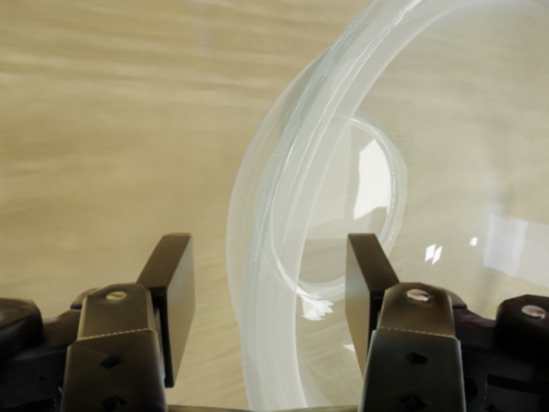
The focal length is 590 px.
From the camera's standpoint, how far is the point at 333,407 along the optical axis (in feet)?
0.258

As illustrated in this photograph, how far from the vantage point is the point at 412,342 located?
7.9 cm

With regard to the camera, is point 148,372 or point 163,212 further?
point 163,212

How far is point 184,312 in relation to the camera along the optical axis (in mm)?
135

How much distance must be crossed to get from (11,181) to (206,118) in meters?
0.064

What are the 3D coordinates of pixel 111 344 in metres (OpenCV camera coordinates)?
(-0.022, 0.019, 0.079)

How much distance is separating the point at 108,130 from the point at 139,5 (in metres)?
0.038

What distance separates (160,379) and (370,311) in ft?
0.175

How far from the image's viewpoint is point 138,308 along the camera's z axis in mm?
99

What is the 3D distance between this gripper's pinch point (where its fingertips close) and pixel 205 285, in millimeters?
63

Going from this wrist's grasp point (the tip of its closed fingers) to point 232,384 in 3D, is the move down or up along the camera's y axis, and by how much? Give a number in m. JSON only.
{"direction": "down", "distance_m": 0.053}

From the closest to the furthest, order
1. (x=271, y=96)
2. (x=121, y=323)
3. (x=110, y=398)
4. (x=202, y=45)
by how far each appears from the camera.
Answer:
(x=110, y=398) → (x=121, y=323) → (x=202, y=45) → (x=271, y=96)

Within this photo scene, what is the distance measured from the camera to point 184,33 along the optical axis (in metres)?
0.184

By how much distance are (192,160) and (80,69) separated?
0.046 meters

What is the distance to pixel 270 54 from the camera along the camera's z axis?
20.5cm

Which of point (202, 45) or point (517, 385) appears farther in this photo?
point (202, 45)

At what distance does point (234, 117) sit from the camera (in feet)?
0.661

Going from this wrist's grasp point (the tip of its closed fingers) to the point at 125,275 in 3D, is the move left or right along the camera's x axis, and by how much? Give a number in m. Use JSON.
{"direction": "left", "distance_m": 0.047}

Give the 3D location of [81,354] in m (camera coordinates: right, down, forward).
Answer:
(-0.025, 0.019, 0.077)

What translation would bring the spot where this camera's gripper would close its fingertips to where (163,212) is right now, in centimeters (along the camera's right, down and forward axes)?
(-3.5, -1.4, 4.1)

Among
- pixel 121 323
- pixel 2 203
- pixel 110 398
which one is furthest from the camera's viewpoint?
pixel 2 203

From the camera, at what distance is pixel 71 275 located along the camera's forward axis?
179 mm

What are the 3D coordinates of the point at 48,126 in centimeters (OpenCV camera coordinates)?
(-6.4, -2.2, 16.6)

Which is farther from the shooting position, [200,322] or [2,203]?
[200,322]

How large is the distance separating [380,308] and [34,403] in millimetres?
65

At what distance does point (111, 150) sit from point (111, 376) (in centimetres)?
11.7

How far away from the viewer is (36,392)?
0.323 ft
